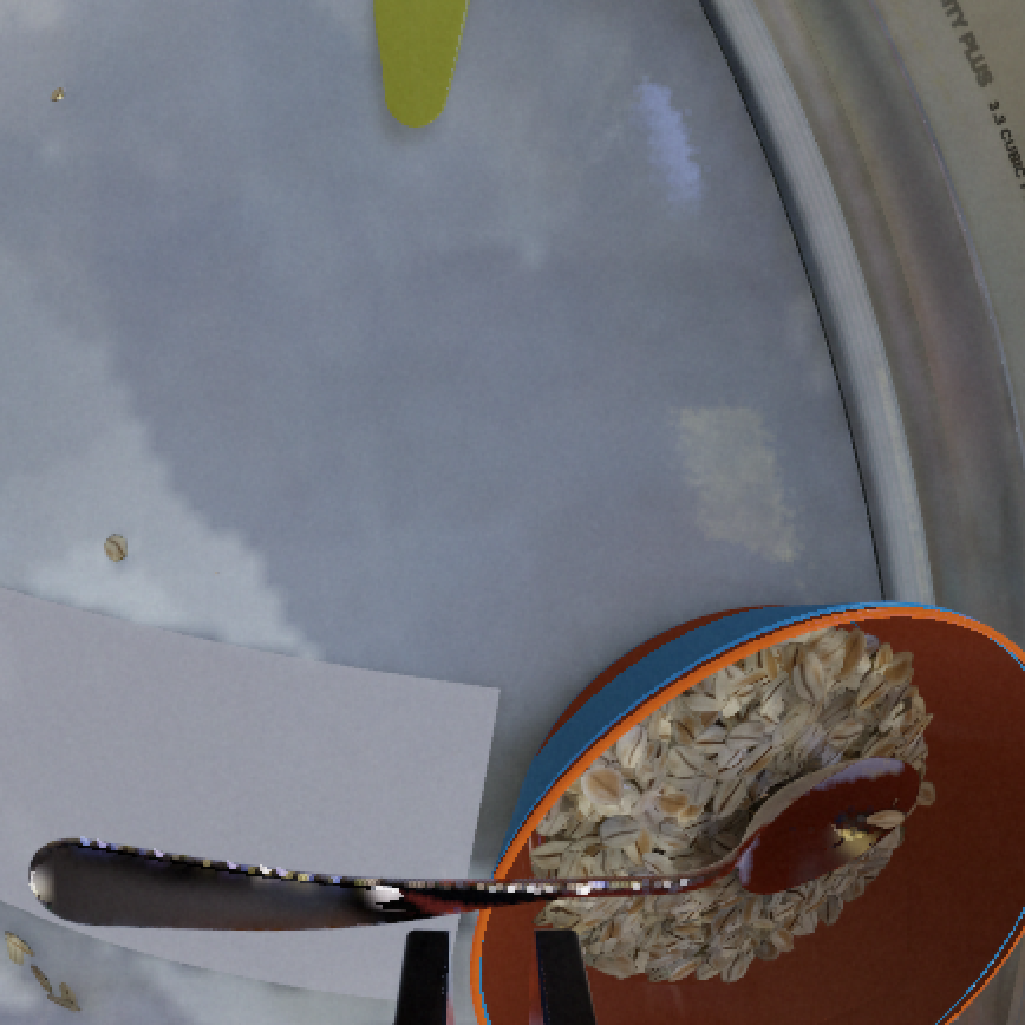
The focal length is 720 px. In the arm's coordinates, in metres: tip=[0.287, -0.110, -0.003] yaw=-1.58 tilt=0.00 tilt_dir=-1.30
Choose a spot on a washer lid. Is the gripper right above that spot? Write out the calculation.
Washer lid: at (565, 412)
Where the gripper would land: (490, 921)
Error right in the image ~ 0.015 m
Error up in the image ~ 0.090 m
Image right, in the arm's axes = (cos(yaw), sin(yaw)) = (cos(-1.58), sin(-1.58)) = (-0.009, -1.000)
Image up, in the arm's axes = (-sin(yaw), cos(yaw)) = (1.000, -0.009)
Move = error right * image right + error up * image up = 0.015 * (-0.009, -1.000) + 0.090 * (1.000, -0.009) = (0.090, -0.016) m
Goal = tip + move = (0.287, -0.110) + (0.090, -0.016) = (0.377, -0.126) m
Length of the move = sqrt(0.090**2 + (-0.016)**2) = 0.091 m
Lined up (within 0.02 m)? 0.091 >= 0.02, so no
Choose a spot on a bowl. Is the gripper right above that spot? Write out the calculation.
Bowl: at (636, 690)
Where the gripper would land: (490, 921)
Error right in the image ~ 0.021 m
Error up in the image ~ 0.047 m
Image right, in the arm's axes = (cos(yaw), sin(yaw)) = (cos(-1.58), sin(-1.58)) = (-0.009, -1.000)
Image up, in the arm's axes = (-sin(yaw), cos(yaw)) = (1.000, -0.009)
Move = error right * image right + error up * image up = 0.021 * (-0.009, -1.000) + 0.047 * (1.000, -0.009) = (0.047, -0.021) m
Goal = tip + move = (0.287, -0.110) + (0.047, -0.021) = (0.334, -0.131) m
Length of the move = sqrt(0.047**2 + (-0.021)**2) = 0.051 m
Lined up (within 0.02 m)? 0.051 >= 0.02, so no
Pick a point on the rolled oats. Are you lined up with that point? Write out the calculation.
Rolled oats: at (721, 756)
Where the gripper would land: (490, 921)
Error right in the image ~ 0.043 m
Error up in the image ~ 0.026 m
Image right, in the arm's axes = (cos(yaw), sin(yaw)) = (cos(-1.58), sin(-1.58)) = (-0.009, -1.000)
Image up, in the arm's axes = (-sin(yaw), cos(yaw)) = (1.000, -0.009)
Move = error right * image right + error up * image up = 0.043 * (-0.009, -1.000) + 0.026 * (1.000, -0.009) = (0.026, -0.043) m
Goal = tip + move = (0.287, -0.110) + (0.026, -0.043) = (0.313, -0.153) m
Length of the move = sqrt(0.026**2 + (-0.043)**2) = 0.050 m
Lined up (within 0.02 m)? 0.050 >= 0.02, so no
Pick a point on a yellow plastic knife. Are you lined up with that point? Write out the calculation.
Yellow plastic knife: at (405, 10)
Where the gripper would land: (490, 921)
Error right in the image ~ -0.019 m
Error up in the image ~ 0.178 m
Image right, in the arm's axes = (cos(yaw), sin(yaw)) = (cos(-1.58), sin(-1.58)) = (-0.009, -1.000)
Image up, in the arm's axes = (-sin(yaw), cos(yaw)) = (1.000, -0.009)
Move = error right * image right + error up * image up = -0.019 * (-0.009, -1.000) + 0.178 * (1.000, -0.009) = (0.178, 0.017) m
Goal = tip + move = (0.287, -0.110) + (0.178, 0.017) = (0.465, -0.093) m
Length of the move = sqrt(0.178**2 + 0.017**2) = 0.179 m
Lined up (within 0.02 m)? 0.179 >= 0.02, so no
